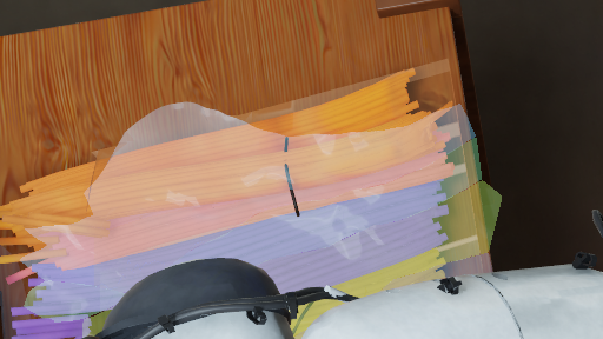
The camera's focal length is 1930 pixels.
### Checking: how far is point x=594, y=38 from my camera right now?
7.6 feet

### Checking: how far is point x=551, y=2 from my camera right now?
7.7 feet

### Checking: how far is point x=196, y=40 from my camera right now?
5.3 feet

### Checking: how far is point x=445, y=21 from my camera right now?
5.3 feet

### Checking: how far is point x=580, y=51 from my camera right now?
7.6 feet

